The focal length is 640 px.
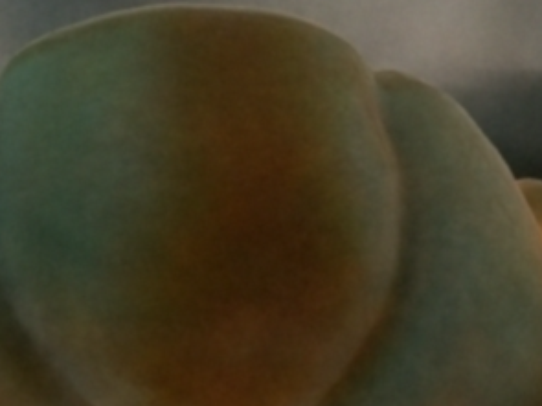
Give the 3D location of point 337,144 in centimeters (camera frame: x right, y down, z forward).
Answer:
(0.6, -0.5, 5.8)

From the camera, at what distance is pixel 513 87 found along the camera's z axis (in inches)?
6.67

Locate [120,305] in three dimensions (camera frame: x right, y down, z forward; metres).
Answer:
(-0.012, 0.008, 0.050)

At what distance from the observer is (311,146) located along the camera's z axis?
0.184 feet

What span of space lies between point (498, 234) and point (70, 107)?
0.137 feet

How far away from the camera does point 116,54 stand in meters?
0.06

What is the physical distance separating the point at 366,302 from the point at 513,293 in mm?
16

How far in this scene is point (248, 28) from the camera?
6.5 centimetres

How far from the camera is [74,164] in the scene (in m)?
0.05

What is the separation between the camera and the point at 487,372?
0.201 ft

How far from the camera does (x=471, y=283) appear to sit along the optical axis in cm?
6.1

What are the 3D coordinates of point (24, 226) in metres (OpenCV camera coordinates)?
(-0.020, 0.002, 0.050)

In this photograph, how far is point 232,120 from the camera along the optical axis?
5.5 cm

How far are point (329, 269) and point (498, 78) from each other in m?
0.13

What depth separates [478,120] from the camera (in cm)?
17.2
